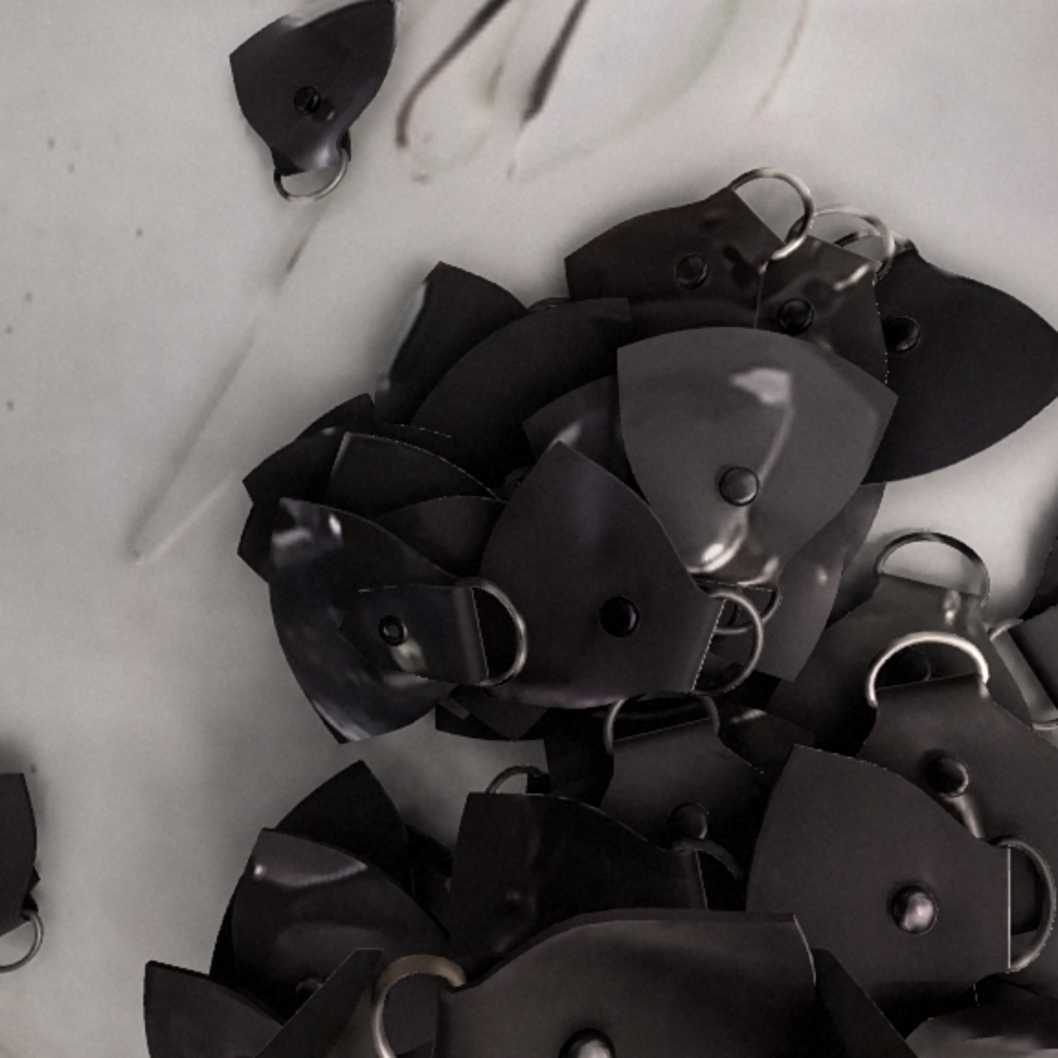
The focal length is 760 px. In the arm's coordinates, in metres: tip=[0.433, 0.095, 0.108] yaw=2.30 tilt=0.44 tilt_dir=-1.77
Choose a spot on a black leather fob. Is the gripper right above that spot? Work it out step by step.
Black leather fob: pixel (665, 248)
Spot straight below the gripper: (628, 896)
Offset right in the picture: about -0.001 m
Offset up in the picture: about 0.139 m
Picture right, in the arm's axes = (cos(yaw), sin(yaw)) = (cos(2.30), sin(2.30)) = (-0.666, 0.746)
Picture up, in the arm's axes = (-sin(yaw), cos(yaw)) = (-0.746, -0.666)
Move = offset right * picture right + offset up * picture up = -0.001 * (-0.666, 0.746) + 0.139 * (-0.746, -0.666) = (-0.103, -0.093) m
New position = tip + move = (0.433, 0.095) + (-0.103, -0.093) = (0.330, 0.002) m
Distance to move = sqrt((-0.103)^2 + (-0.093)^2) = 0.139 m
Lined up (within 0.02 m)? 0.139 >= 0.02, so no
